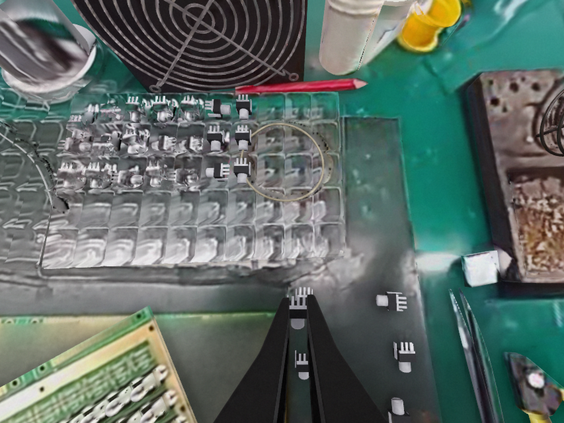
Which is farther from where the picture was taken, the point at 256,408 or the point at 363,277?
the point at 363,277

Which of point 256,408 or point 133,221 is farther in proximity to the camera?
point 133,221

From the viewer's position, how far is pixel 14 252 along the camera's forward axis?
0.168 m

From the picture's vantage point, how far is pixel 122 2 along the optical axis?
0.147m

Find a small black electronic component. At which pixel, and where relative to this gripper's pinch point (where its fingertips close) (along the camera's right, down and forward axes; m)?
(297, 312), offset (0.000, 0.003, -0.001)

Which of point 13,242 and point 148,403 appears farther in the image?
point 13,242

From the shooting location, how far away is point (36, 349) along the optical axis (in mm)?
158

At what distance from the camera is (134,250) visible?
166 mm

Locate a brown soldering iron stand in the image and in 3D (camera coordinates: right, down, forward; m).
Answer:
[528,116], at (0.175, -0.067, 0.161)

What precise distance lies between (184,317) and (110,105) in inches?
6.07

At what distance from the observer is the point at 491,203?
0.522 ft

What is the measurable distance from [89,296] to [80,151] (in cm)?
9.8

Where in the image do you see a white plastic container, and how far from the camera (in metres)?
(354, 29), 0.152 metres

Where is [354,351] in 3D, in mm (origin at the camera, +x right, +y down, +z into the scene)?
(45, 86, 147)

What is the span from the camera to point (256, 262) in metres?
0.162

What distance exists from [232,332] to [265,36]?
20.1cm

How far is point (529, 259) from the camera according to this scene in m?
0.147

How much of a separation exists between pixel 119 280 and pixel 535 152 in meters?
0.291

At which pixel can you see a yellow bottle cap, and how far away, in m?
(437, 15), 0.196 m

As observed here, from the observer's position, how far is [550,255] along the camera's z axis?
0.481 feet

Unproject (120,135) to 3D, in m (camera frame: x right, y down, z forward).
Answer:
(-0.117, -0.055, 0.185)
